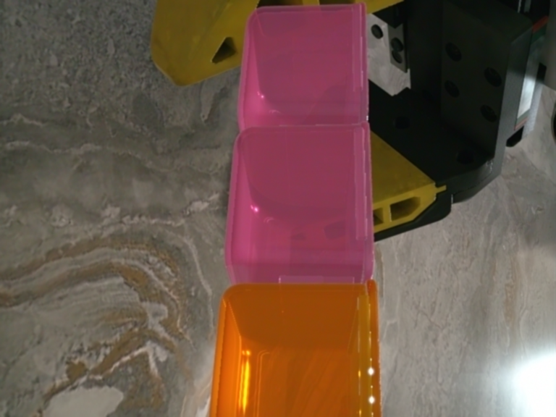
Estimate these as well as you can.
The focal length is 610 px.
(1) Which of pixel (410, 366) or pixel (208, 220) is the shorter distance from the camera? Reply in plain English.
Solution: Between pixel (208, 220) and pixel (410, 366), the nearer to the camera turns out to be pixel (208, 220).
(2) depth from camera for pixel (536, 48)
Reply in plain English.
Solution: The depth of pixel (536, 48) is 16.8 centimeters.
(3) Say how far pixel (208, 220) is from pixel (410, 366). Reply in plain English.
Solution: The 3D distance between pixel (208, 220) and pixel (410, 366) comes to 11.4 centimeters.
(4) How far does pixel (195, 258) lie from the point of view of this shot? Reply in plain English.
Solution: The z-distance from the camera to pixel (195, 258) is 19.2 centimeters.
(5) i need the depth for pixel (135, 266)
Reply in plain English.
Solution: Pixel (135, 266) has a depth from the camera of 17.5 centimeters.
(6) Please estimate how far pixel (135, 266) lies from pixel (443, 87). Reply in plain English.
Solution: As the crow flies, pixel (135, 266) to pixel (443, 87) is 11.2 centimeters.
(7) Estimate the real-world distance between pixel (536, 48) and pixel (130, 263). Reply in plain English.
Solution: The vector from pixel (536, 48) to pixel (130, 263) has a length of 12.9 centimeters.
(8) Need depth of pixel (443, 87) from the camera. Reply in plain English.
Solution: In camera coordinates, pixel (443, 87) has a depth of 19.6 centimeters.
